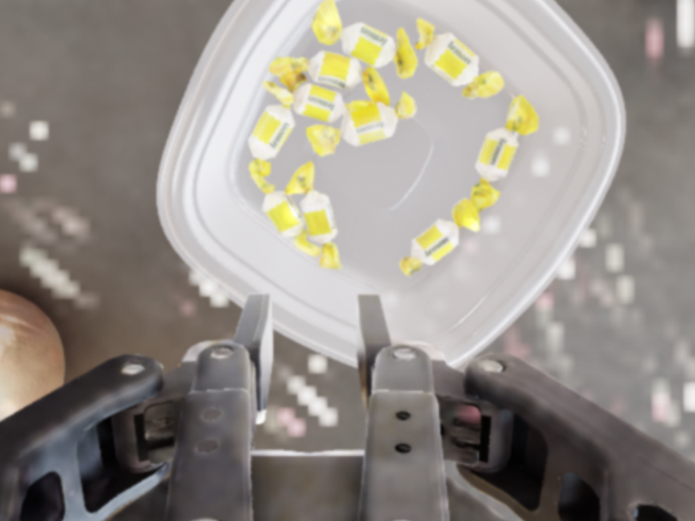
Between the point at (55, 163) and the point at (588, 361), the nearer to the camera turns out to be the point at (55, 163).
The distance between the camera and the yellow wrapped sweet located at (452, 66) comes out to 27.0 cm.
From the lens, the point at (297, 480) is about 9.1 cm away.
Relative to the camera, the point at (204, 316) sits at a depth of 31.6 cm.
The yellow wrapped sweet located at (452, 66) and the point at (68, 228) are 20.9 cm apart.
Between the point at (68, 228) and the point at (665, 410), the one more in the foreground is the point at (68, 228).
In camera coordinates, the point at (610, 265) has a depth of 32.2 cm.
